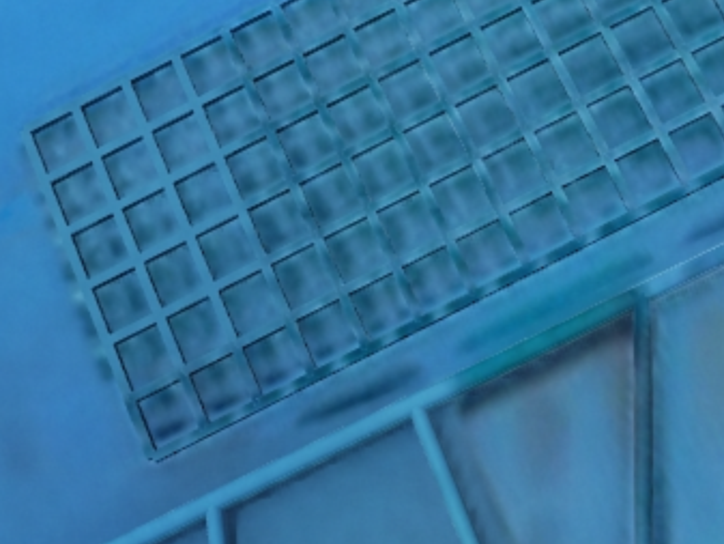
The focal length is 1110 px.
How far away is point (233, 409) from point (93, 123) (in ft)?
0.167

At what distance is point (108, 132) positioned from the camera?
0.175 m

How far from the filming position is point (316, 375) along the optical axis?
15.7cm

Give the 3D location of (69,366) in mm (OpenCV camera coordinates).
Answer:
(-42, 14, 167)

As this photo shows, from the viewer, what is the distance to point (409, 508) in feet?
0.494

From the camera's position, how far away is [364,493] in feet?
0.501

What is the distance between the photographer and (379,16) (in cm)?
17.0

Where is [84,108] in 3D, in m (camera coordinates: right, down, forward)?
(-0.042, -0.025, 0.177)

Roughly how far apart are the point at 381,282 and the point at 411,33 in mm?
38

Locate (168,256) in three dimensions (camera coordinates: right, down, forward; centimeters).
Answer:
(-2.8, -0.2, 16.8)

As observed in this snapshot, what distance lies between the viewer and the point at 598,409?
14.9 cm

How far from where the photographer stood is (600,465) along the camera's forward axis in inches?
5.77

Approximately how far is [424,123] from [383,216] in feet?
0.050

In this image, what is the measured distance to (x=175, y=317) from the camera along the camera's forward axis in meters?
0.165

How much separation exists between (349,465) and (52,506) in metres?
0.043

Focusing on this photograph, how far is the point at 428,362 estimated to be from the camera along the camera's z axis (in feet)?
0.510
